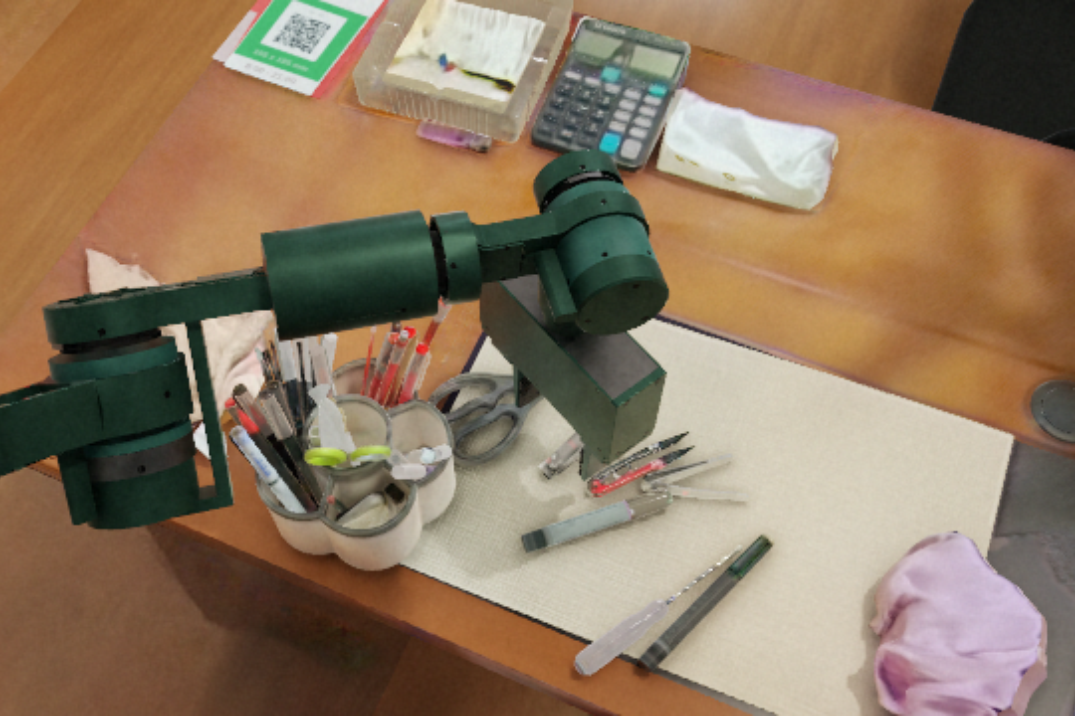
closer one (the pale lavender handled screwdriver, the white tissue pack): pale lavender handled screwdriver
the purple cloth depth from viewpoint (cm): 83.6
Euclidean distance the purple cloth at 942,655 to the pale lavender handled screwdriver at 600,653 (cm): 24.3
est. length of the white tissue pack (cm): 16.2
